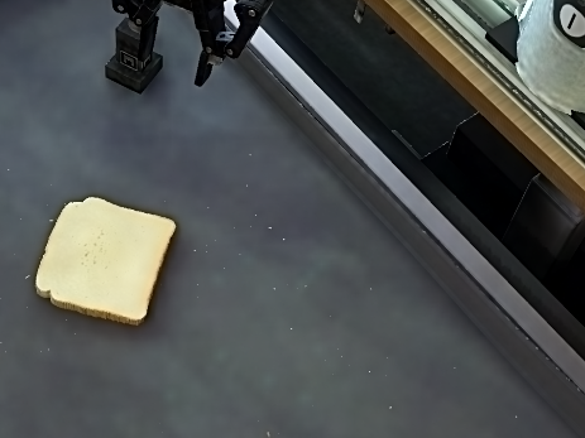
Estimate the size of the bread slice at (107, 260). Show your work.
Actual size ~ 10.2 cm
Edge pixels: (48, 241), (157, 277)
Apparent size = sqrt((157 - 48)**2 + (277 - 241)**2) = 115 px
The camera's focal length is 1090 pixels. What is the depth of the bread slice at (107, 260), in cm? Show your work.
Depth = focal length * actual size / apparent size = 1090 * 10.2 / 115 = 96.7 cm
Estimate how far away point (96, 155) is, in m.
1.032
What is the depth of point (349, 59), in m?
2.133
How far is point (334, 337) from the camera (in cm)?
94.7
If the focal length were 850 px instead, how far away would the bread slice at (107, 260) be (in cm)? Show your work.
Depth = focal length * actual size / apparent size = 850 * 10.2 / 115 = 75.4 cm
